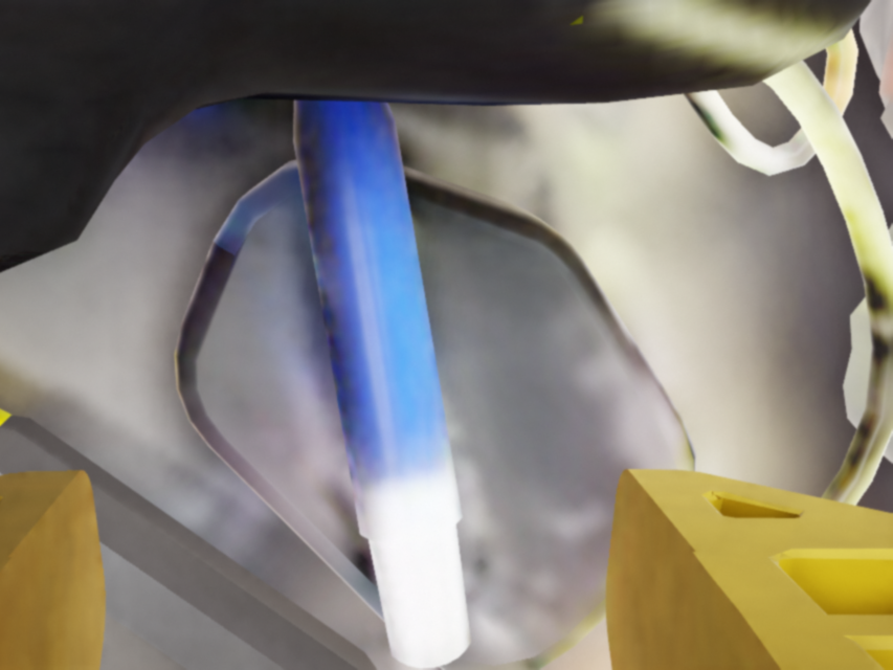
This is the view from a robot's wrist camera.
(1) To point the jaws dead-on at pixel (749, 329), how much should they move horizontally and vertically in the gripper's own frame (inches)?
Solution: right by 2.0, down by 0.8
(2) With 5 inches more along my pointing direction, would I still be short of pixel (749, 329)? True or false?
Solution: false
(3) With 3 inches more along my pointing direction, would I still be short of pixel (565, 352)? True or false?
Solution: false
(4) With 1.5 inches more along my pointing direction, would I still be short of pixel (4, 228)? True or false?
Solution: false
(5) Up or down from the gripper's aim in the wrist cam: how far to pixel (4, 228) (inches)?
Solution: up by 0.6
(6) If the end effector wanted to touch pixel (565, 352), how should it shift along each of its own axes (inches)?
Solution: right by 0.9, down by 0.5, forward by 1.8
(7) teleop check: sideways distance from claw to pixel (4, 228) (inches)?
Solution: left by 1.1
